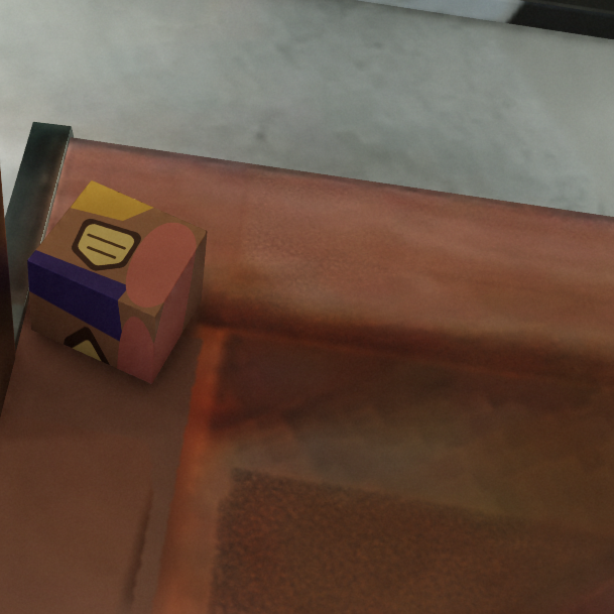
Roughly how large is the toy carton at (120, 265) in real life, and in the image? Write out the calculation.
Real size ≈ 10.2 cm
Endpoints: (81, 352), (148, 205)
Size in pixels = √((148 - 81)² + (352 - 205)²) = 162 px
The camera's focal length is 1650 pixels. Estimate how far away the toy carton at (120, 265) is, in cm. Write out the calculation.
Depth = focal length × real size / size in pixels = 1650 × 10.2 / 162 = 103.9 cm
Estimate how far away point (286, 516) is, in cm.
97.1
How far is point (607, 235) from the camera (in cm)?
111.2
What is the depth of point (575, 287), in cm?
108.3
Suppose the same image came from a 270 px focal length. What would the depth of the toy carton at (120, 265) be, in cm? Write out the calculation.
Depth = focal length × real size / size in pixels = 270 × 10.2 / 162 = 17.0 cm
